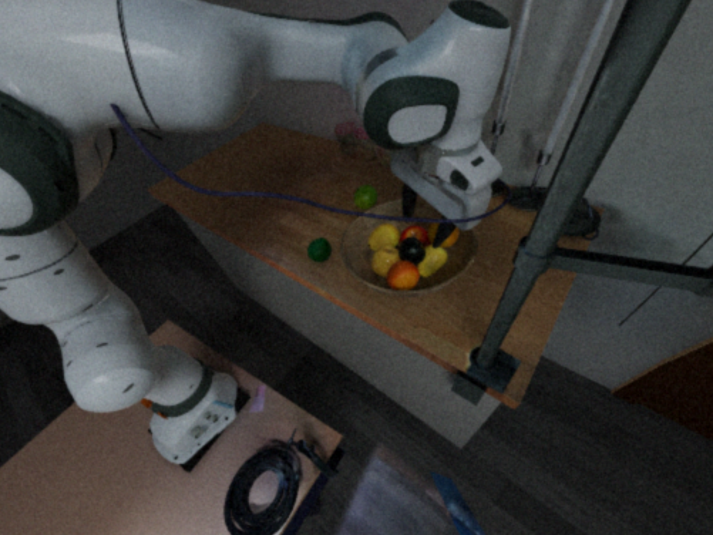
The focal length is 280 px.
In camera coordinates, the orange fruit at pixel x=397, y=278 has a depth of 62.2 cm.
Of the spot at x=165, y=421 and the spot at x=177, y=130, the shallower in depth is the spot at x=177, y=130.
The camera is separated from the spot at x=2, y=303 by 35.6 cm.
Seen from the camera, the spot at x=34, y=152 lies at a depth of 25.1 cm.
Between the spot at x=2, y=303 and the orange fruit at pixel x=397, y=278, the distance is 58.5 cm.
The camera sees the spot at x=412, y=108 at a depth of 33.3 cm.
